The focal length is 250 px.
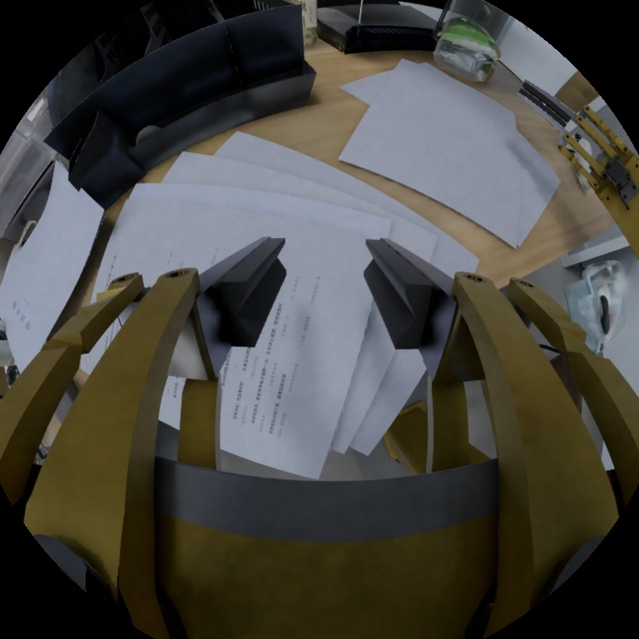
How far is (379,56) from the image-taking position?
231 millimetres

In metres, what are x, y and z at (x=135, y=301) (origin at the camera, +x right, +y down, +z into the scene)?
(-0.044, -0.004, 0.048)

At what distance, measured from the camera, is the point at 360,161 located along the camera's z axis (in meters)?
0.208

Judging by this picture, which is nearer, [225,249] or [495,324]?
[495,324]

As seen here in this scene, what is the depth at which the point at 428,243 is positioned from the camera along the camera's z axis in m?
0.200

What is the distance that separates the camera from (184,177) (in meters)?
0.211

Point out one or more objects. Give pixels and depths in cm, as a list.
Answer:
- white paper sheets (410, 112): 21.4 cm
- white paper form (262, 149): 21.3 cm

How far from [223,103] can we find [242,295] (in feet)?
0.896

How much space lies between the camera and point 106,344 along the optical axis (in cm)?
19.5

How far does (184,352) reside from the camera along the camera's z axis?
0.054m

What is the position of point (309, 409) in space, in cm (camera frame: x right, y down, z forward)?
(-0.8, 7.2, 18.8)

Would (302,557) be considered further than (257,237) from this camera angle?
No

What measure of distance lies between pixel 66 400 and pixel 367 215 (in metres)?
0.399

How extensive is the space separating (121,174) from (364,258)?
0.299 meters

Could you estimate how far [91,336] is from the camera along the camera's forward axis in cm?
2.9

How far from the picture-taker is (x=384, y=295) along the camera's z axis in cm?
8.9

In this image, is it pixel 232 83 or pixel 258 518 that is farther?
pixel 232 83

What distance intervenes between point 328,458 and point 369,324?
89.0cm
